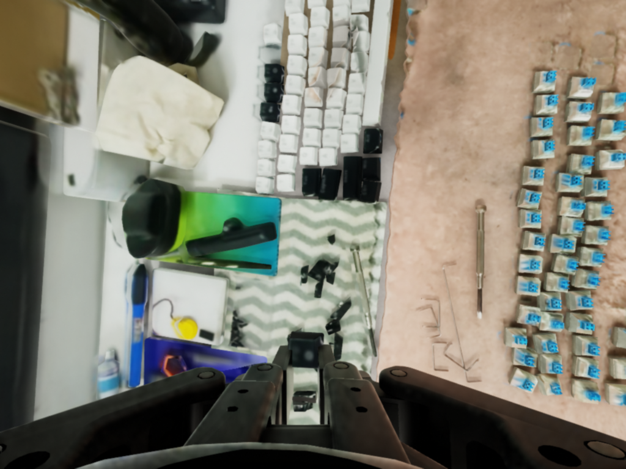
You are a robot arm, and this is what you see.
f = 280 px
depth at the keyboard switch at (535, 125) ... 22 centimetres
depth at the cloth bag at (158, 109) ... 24 centimetres
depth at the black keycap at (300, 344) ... 13 centimetres
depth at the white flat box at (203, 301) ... 27 centimetres
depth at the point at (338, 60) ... 25 centimetres
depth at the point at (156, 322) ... 28 centimetres
